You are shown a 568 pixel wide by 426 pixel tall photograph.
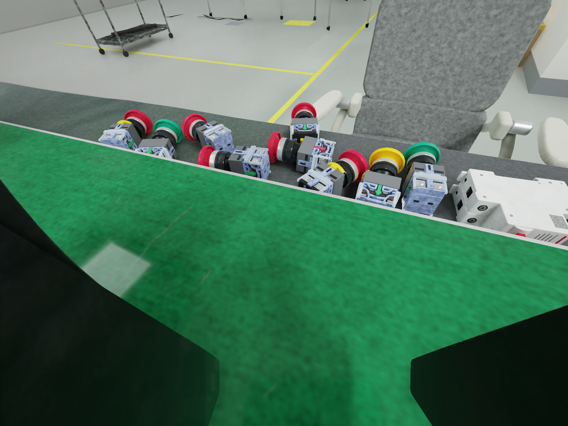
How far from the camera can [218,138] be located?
304 mm

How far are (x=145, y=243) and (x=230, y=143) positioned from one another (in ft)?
0.642

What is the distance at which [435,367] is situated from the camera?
68mm

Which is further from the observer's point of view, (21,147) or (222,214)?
(21,147)

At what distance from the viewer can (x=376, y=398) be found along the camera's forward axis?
4.06 inches

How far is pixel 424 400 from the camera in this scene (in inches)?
2.88

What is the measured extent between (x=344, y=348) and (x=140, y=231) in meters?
0.152

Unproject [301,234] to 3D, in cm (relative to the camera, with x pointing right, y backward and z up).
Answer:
(1.2, -16.2, -1.5)

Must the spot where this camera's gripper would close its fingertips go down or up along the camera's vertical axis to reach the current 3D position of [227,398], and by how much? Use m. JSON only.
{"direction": "down", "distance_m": 0.027}

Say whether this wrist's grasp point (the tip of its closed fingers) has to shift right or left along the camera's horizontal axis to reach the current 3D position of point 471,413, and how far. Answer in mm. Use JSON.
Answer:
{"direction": "right", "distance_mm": 33}

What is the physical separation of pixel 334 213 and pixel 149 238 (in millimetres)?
131

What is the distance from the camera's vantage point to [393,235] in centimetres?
15.8

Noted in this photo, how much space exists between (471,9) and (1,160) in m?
0.927

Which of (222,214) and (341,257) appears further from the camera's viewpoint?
(222,214)

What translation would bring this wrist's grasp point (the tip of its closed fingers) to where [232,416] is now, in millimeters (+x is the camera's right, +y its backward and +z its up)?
(-32, -21, -32)

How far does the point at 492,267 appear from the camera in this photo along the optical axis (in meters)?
0.140

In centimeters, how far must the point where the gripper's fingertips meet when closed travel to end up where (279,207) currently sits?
11.5

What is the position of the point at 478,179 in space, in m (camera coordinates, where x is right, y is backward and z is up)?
(0.188, -0.231, 0.033)

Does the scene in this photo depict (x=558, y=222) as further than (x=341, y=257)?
Yes

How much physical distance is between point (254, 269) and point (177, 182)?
0.111m

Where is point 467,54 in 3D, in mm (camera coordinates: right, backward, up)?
(485, -632, 418)

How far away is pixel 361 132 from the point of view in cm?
85.6

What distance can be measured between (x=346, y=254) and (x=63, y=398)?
0.139 metres

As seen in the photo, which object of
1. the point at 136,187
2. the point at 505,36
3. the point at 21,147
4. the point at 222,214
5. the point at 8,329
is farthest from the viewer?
the point at 505,36

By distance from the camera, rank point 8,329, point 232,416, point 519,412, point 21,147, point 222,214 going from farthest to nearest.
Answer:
point 21,147 > point 222,214 > point 232,416 > point 519,412 > point 8,329

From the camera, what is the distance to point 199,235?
165 millimetres

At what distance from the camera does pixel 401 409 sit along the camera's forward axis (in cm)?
10.0
